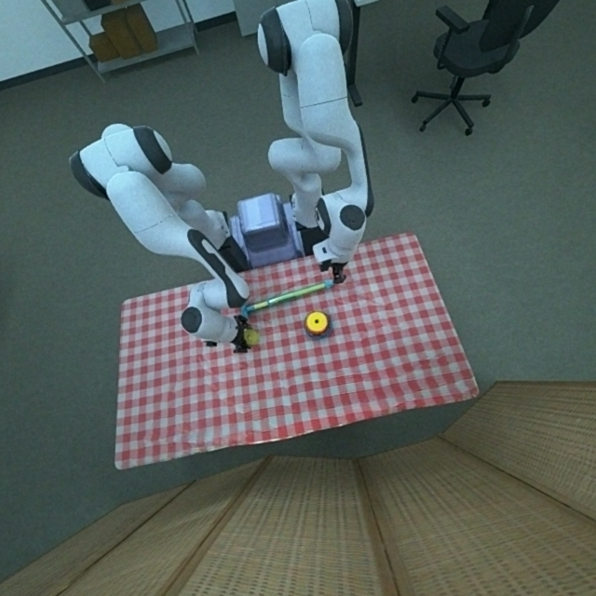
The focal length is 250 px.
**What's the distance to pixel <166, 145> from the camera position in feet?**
Close to 2.0 feet.

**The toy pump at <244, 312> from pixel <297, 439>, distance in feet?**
Somewhere around 3.2 feet.

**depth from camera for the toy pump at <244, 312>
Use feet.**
Close to 3.5 feet.

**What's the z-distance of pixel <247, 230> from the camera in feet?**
4.0 feet.

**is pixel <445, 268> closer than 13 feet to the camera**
Yes.

